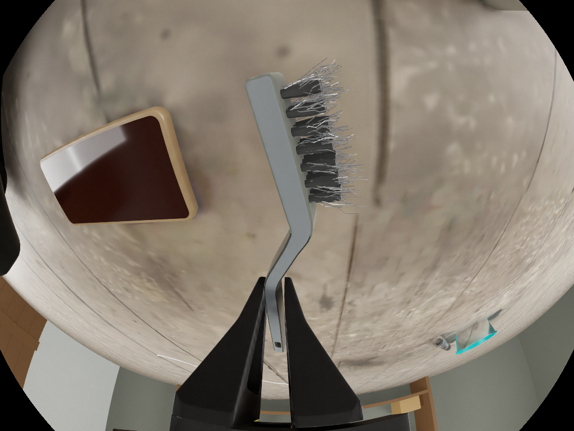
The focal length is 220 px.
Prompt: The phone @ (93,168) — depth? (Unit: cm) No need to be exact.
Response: 11 centimeters

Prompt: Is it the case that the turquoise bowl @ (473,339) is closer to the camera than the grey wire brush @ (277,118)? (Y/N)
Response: N

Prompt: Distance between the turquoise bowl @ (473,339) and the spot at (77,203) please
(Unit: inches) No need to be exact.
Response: 29 inches

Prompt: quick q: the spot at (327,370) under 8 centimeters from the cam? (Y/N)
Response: Y

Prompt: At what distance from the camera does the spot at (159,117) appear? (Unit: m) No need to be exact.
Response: 0.09 meters

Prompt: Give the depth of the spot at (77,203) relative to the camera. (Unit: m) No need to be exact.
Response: 0.13 meters

